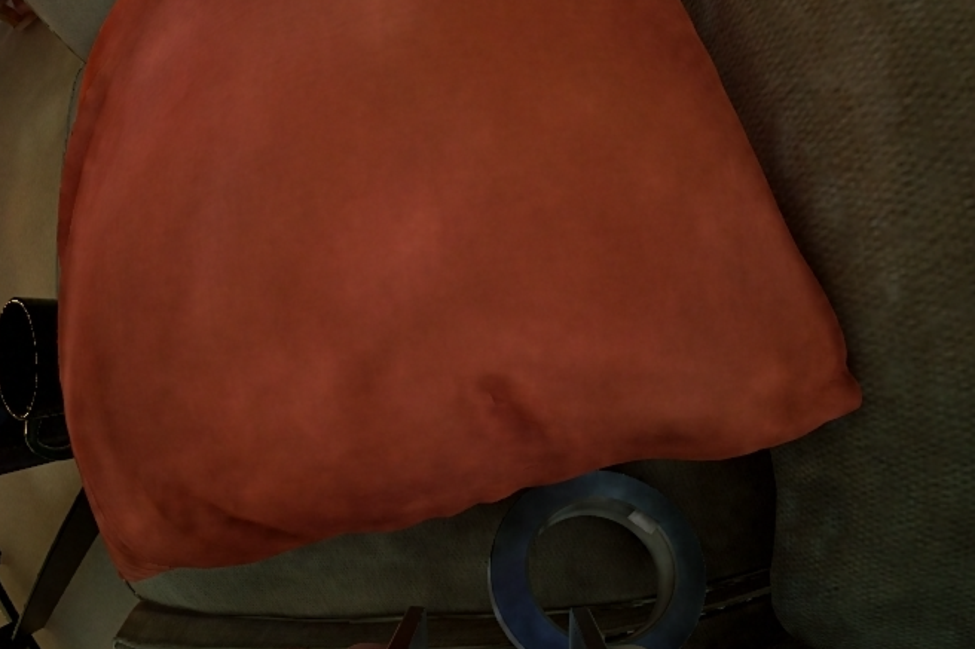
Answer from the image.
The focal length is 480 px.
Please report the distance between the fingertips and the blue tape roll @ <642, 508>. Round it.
about 4 in

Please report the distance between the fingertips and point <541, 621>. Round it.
about 2 in

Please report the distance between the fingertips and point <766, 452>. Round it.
about 8 in

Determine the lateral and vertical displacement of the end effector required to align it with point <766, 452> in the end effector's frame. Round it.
right 6 in and up 2 in

